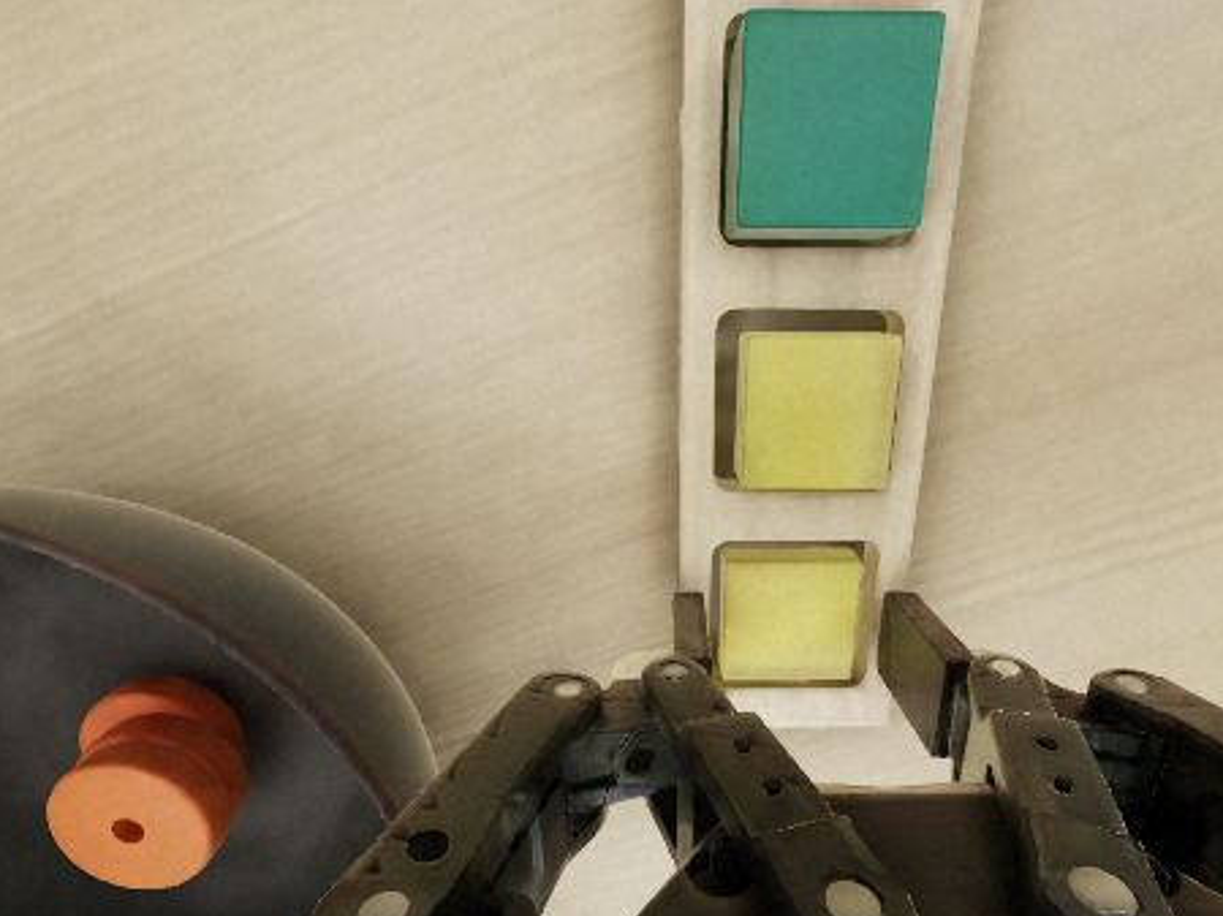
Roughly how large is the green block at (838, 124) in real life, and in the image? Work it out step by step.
Actual size ≈ 3.6 cm
Opposite edges: (728, 122), (931, 127)
Apparent size = √((931 - 728)² + (127 - 122)²) = 203 px
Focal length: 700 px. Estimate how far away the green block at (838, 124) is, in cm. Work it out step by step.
Distance = focal length × actual size / apparent size = 700 × 3.6 / 203 = 12.4 cm
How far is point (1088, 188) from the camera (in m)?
0.150
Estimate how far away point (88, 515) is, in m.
0.120
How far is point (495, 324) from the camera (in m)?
0.158
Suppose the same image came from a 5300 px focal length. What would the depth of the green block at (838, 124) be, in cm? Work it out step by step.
Distance = focal length × actual size / apparent size = 5300 × 3.6 / 203 = 94.0 cm
